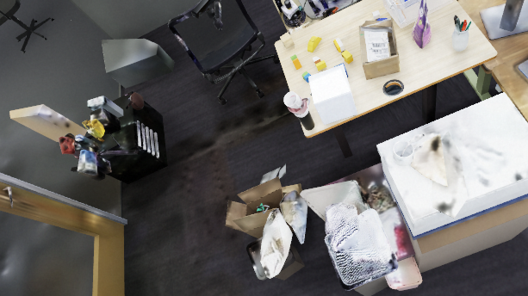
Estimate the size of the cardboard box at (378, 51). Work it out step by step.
True size ≈ 26.4 cm
Endpoints: (373, 20), (383, 76)
Apparent size = √((383 - 373)² + (76 - 20)²) = 57 px
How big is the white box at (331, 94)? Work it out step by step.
True size ≈ 22.6 cm
Endpoints: (323, 71), (340, 119)
Apparent size = √((340 - 323)² + (119 - 71)²) = 51 px
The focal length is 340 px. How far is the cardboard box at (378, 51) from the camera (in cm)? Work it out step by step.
Distance = focal length · true size / apparent size = 340 · 26.4 / 57 = 157.5 cm
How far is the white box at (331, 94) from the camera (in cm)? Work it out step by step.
Distance = focal length · true size / apparent size = 340 · 22.6 / 51 = 150.7 cm
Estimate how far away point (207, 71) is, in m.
2.53
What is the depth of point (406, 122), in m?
2.40
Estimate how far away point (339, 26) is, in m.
1.77
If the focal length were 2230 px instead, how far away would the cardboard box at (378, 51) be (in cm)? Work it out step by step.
Distance = focal length · true size / apparent size = 2230 · 26.4 / 57 = 1032.8 cm
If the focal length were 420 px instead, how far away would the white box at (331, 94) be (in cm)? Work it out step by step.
Distance = focal length · true size / apparent size = 420 · 22.6 / 51 = 186.1 cm
